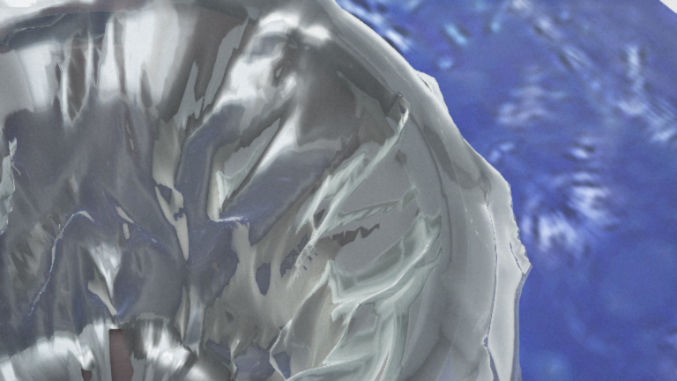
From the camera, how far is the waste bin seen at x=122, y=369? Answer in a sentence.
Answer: The waste bin seen at x=122, y=369 sits about 48 cm away.
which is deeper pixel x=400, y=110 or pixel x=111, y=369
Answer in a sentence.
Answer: The farther one is pixel x=111, y=369.
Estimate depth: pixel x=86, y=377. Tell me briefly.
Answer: Looks like 47 cm.
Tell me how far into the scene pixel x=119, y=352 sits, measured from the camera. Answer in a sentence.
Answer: The camera is 48 cm from pixel x=119, y=352.
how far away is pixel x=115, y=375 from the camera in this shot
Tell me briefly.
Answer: 48 cm.
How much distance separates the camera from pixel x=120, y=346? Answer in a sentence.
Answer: That's 48 cm.
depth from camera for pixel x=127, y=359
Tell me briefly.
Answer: About 48 cm.
